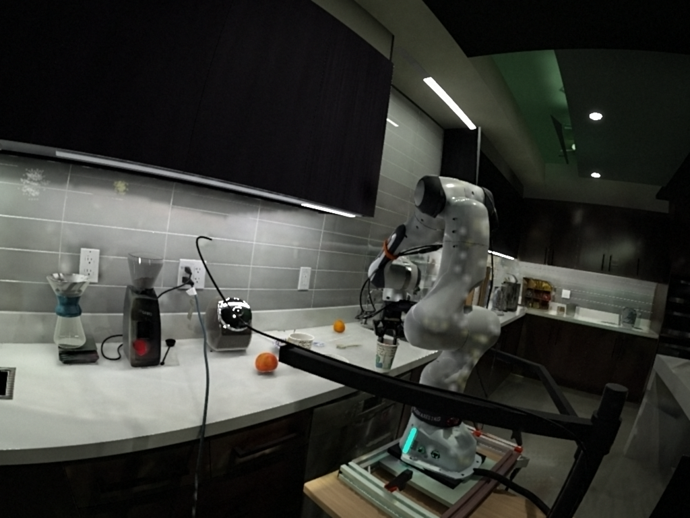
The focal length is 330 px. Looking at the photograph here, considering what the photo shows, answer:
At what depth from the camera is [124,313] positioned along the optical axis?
0.898 meters

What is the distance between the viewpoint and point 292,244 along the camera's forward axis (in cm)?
158.1

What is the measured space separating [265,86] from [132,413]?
3.297 feet

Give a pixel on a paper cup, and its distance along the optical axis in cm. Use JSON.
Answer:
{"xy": [384, 351], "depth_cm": 120.2}

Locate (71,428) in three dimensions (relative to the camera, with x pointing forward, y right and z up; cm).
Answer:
(47.1, -57.8, -35.8)

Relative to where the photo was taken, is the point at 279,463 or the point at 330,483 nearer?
the point at 330,483

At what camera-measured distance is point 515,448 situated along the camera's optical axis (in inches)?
29.71

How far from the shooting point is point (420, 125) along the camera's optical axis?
7.589 ft

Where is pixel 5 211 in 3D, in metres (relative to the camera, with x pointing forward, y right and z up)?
(0.645, -1.059, 0.148)

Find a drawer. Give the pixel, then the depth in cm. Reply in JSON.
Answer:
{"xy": [281, 440], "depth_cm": 82.4}

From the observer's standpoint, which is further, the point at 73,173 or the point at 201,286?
the point at 201,286

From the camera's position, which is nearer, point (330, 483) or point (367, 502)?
point (367, 502)

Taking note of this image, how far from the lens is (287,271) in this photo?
1.577 meters

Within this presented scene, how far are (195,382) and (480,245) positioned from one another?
2.788ft

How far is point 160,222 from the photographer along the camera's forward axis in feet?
3.564

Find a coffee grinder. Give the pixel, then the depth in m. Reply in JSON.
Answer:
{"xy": [136, 300], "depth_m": 0.848}

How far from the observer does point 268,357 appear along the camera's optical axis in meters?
1.029

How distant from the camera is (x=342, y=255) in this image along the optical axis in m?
1.858

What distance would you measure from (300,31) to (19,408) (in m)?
1.406

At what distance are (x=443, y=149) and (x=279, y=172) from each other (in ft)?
6.489
